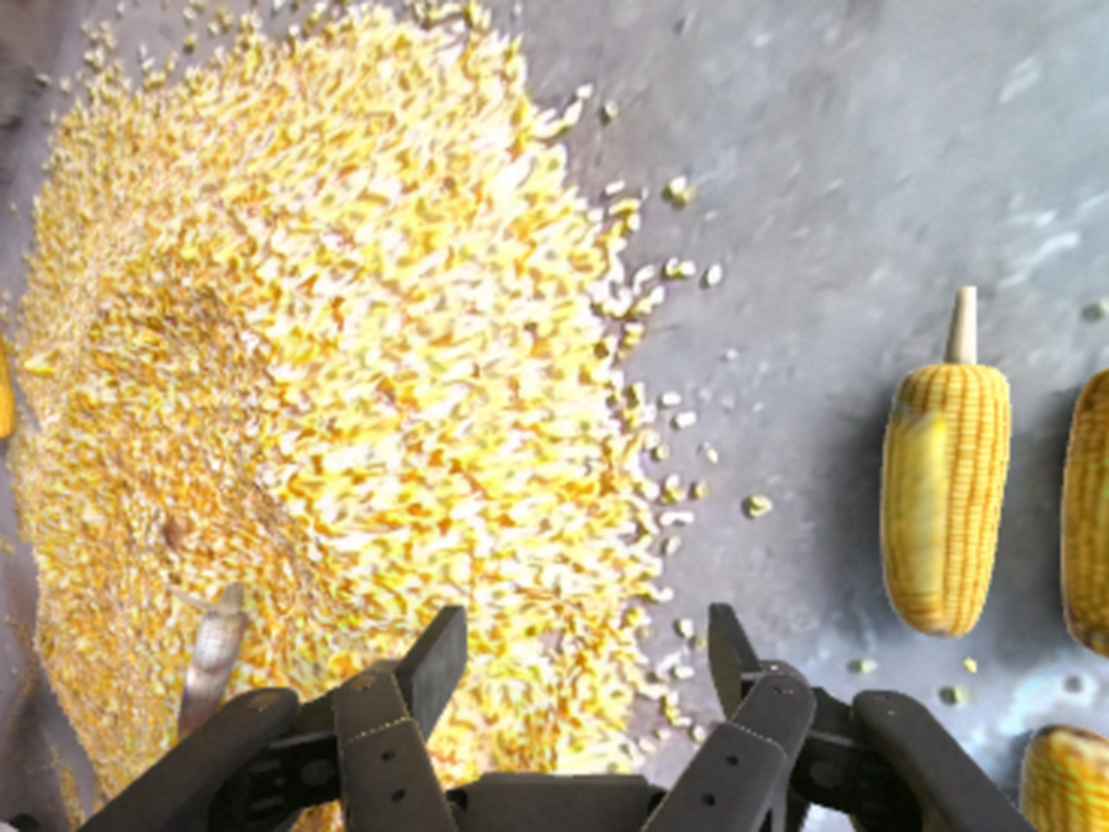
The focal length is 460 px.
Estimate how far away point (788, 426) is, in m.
0.33
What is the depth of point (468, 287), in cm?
35.3
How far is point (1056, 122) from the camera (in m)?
0.27
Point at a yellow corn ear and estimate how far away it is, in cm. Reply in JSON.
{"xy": [929, 423], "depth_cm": 25.9}
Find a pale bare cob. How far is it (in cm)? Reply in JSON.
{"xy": [200, 694], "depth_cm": 40.1}
